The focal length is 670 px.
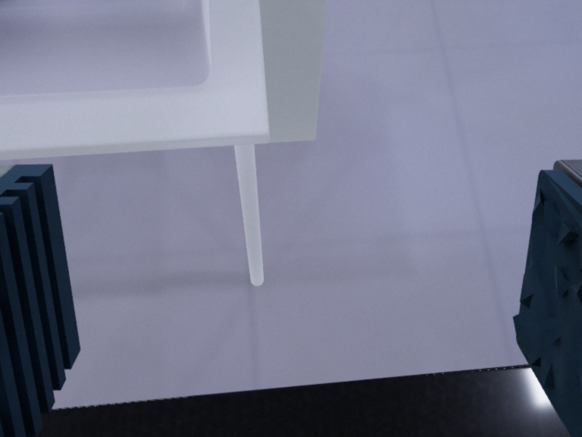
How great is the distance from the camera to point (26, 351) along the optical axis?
0.07 metres

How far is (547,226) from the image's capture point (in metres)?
0.07

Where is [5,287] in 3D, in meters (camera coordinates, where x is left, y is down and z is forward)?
(0.026, 0.006, 0.062)

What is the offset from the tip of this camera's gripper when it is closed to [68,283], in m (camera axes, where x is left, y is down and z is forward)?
(0.026, 0.003, 0.000)

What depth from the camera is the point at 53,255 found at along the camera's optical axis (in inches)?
2.91

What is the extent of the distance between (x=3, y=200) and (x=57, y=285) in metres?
0.01

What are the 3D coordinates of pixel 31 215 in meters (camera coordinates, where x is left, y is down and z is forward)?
(0.026, 0.000, 0.068)

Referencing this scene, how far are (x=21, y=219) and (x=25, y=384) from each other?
0.02 metres

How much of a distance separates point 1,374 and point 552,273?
0.179 feet

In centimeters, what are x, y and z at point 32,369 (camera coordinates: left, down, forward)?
(2.7, 1.6, 7.0)

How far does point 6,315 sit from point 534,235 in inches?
2.18

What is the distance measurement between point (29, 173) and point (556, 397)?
60 mm

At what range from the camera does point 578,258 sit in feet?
0.21

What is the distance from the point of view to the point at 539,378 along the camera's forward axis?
0.07 m

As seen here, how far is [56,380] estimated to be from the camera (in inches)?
2.96

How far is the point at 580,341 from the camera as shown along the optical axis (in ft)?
0.21

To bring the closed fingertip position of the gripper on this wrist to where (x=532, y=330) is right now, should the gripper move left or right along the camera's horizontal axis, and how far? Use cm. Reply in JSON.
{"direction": "right", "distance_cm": 2.7}

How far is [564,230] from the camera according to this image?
0.07 meters

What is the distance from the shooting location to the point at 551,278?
0.07 m

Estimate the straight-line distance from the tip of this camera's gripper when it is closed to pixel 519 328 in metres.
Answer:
0.03
